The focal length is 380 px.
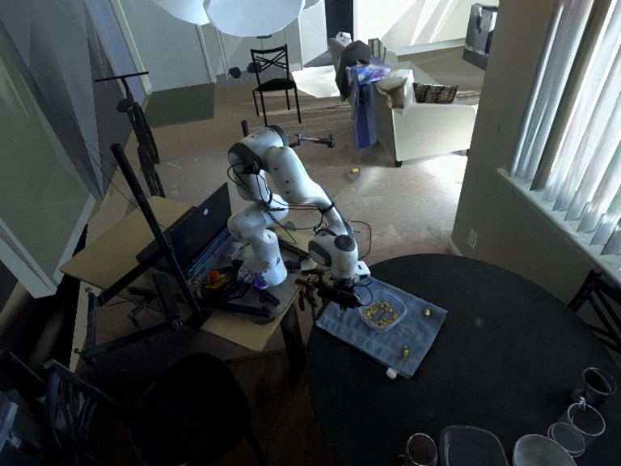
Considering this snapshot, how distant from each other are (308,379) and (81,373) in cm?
171.3

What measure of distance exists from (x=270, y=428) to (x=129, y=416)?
2.257 feet

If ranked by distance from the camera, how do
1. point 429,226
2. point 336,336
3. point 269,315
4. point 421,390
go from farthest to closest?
1. point 429,226
2. point 269,315
3. point 336,336
4. point 421,390

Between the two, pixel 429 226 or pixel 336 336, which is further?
pixel 429 226

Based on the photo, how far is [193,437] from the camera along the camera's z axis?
149.8 centimetres

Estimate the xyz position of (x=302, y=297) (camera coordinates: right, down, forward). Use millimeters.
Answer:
(-39, 297, 1745)

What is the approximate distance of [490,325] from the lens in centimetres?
144.2

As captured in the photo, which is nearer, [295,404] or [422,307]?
[422,307]

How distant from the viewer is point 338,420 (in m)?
1.227

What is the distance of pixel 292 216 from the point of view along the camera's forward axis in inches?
128.24

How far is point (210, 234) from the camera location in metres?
1.787

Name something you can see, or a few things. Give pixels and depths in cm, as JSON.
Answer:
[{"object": "chair", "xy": [593, 275], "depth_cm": 142.0}, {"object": "clear container", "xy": [399, 307], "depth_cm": 148.4}, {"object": "copper mug", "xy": [416, 453], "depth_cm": 113.3}, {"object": "grey mug", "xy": [592, 380], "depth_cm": 120.4}, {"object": "clear glass mug", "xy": [569, 425], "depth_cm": 103.1}]

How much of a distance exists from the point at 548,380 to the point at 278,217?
1.099 meters

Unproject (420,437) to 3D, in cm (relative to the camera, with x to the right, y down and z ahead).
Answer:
(32.3, 59.8, 110.5)

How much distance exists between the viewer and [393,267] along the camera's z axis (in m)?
1.705

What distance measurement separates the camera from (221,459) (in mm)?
1857

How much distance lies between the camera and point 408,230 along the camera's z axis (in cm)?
298.0

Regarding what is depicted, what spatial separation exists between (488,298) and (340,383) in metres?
0.704
